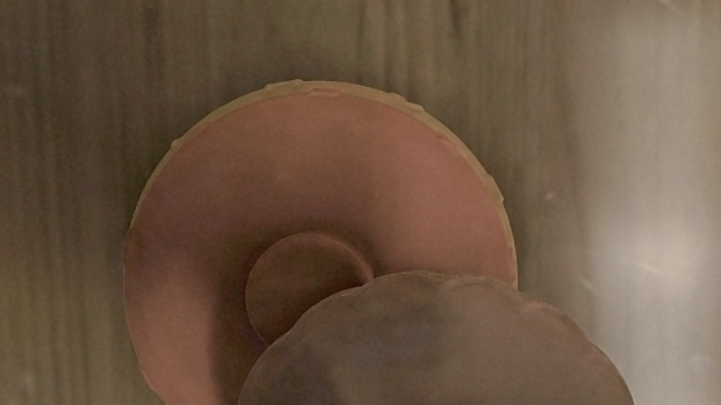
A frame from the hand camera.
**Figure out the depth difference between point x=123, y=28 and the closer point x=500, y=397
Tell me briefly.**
It's 80 millimeters deeper.

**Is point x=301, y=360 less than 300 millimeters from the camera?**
Yes.

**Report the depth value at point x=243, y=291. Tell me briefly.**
The depth is 194 millimeters.

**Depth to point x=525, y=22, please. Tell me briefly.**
Point x=525, y=22 sits about 222 millimeters away.

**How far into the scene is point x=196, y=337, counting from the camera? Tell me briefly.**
Roughly 196 millimeters from the viewpoint.

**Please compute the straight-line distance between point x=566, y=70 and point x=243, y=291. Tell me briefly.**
roughly 95 millimeters

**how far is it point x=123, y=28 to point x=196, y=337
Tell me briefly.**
My estimate is 82 millimeters.

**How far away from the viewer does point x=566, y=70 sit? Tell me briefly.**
Around 221 millimeters.

